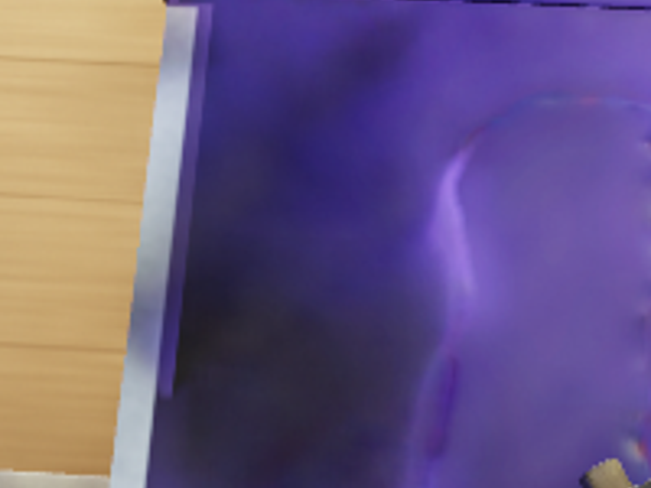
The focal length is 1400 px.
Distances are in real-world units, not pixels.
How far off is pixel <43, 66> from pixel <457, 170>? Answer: 100.2 centimeters
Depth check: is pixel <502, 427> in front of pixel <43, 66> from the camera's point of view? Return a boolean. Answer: true
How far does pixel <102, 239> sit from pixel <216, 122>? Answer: Just about 80.8 centimeters.
